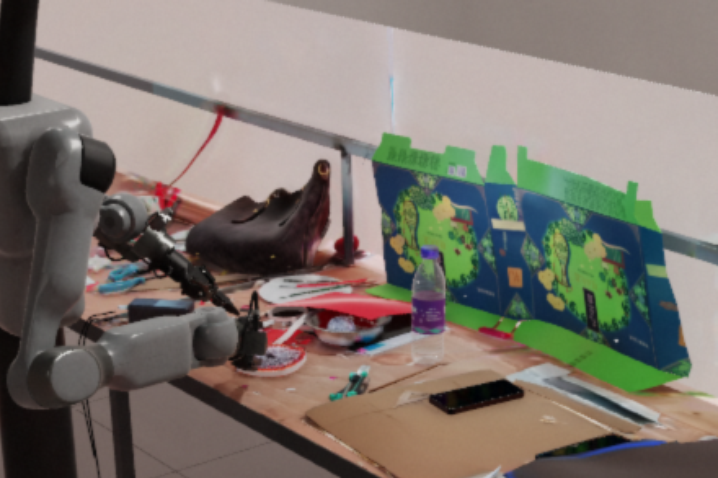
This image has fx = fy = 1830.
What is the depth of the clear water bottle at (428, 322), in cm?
351.9
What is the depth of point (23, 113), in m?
2.970
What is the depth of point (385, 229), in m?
3.882
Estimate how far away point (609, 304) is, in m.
3.353
